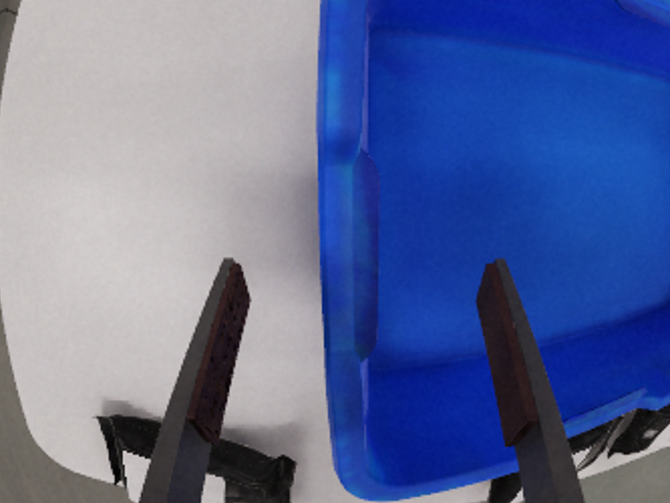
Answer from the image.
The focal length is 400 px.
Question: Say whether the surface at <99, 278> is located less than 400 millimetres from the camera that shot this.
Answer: Yes.

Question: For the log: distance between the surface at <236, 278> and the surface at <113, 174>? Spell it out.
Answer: One hundred five millimetres.

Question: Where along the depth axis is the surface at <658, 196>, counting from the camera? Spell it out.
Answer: Two hundred twenty-two millimetres.

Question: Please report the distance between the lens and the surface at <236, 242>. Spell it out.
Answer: One hundred ninety-five millimetres.

